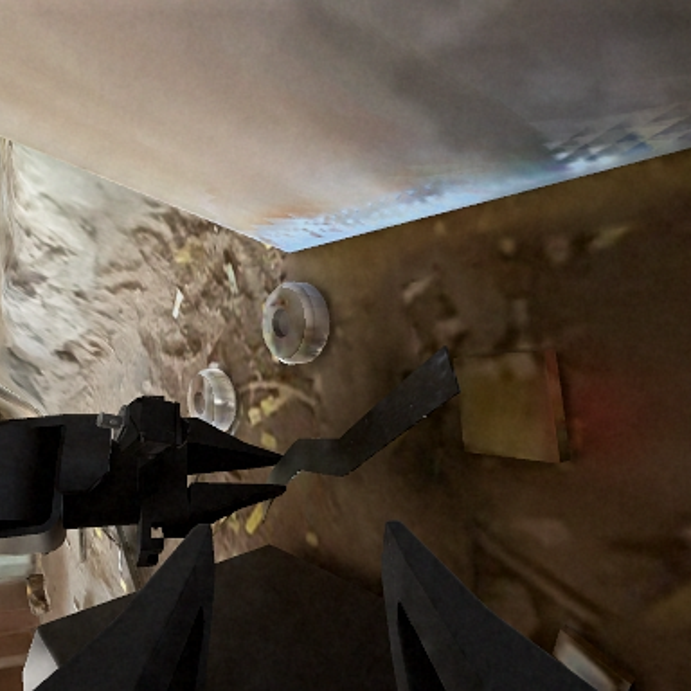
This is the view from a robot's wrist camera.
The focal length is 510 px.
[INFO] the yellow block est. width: 6.5 centimeters
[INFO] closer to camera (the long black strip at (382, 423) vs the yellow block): the long black strip
